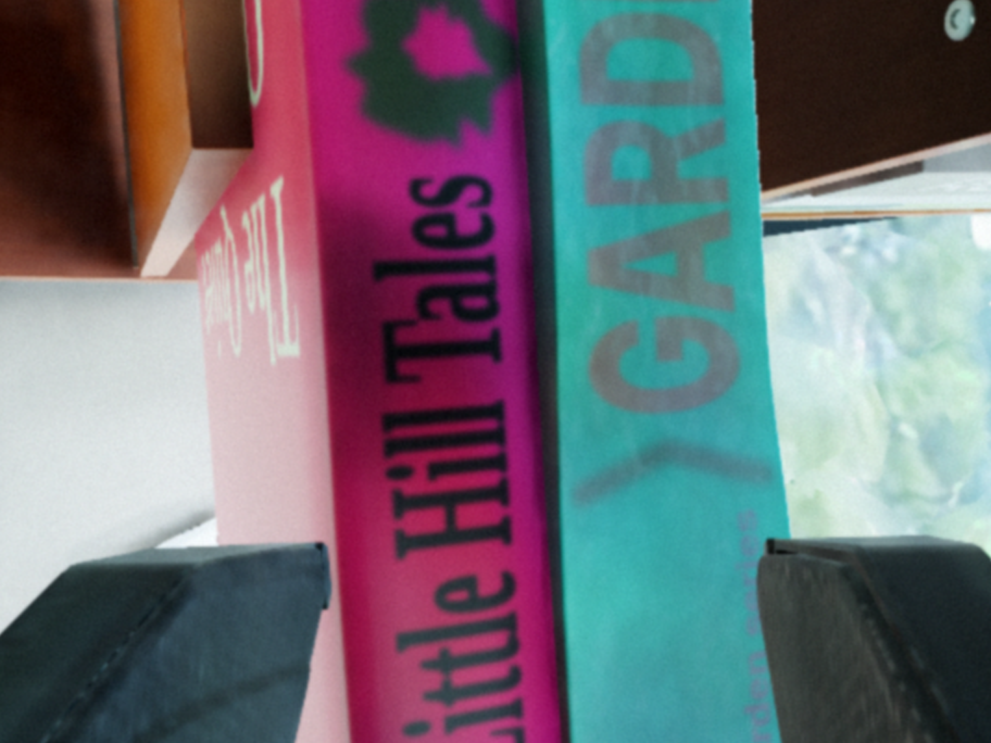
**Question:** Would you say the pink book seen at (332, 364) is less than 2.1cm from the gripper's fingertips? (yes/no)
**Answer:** no

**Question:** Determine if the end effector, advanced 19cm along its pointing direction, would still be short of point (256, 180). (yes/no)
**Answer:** no

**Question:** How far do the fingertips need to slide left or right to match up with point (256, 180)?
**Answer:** left 4.2cm

